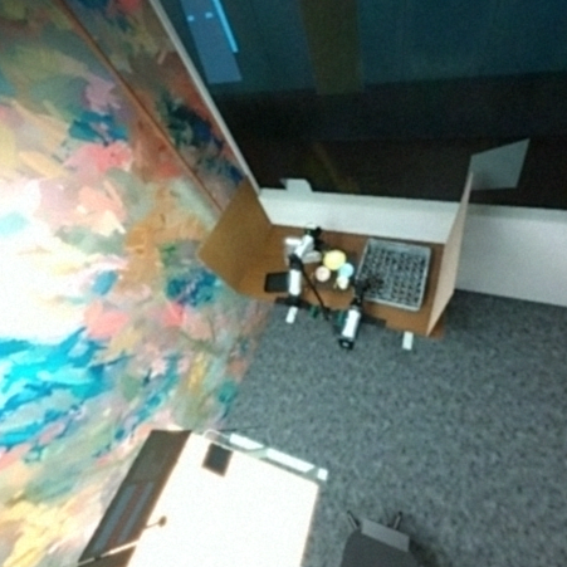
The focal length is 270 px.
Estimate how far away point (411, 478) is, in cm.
208.1
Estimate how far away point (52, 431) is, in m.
1.26
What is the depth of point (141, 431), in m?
1.72
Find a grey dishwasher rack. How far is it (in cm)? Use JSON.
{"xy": [421, 250], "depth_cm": 213.0}
